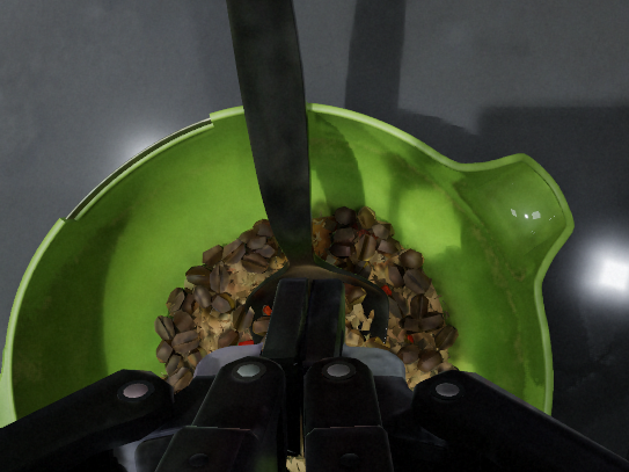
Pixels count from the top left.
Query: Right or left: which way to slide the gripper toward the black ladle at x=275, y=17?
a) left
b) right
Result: a
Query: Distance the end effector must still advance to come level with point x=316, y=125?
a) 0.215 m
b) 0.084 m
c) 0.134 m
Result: c
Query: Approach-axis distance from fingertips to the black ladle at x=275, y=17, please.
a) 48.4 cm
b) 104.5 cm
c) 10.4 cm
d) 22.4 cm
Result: c
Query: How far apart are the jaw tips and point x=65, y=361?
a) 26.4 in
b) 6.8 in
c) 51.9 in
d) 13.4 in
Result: b
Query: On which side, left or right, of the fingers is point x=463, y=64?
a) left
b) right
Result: b
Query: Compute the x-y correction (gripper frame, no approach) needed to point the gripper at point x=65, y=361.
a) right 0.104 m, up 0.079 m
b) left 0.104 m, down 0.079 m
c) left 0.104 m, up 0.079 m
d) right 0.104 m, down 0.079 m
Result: b
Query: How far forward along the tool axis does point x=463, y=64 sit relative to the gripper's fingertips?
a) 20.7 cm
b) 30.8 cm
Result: a
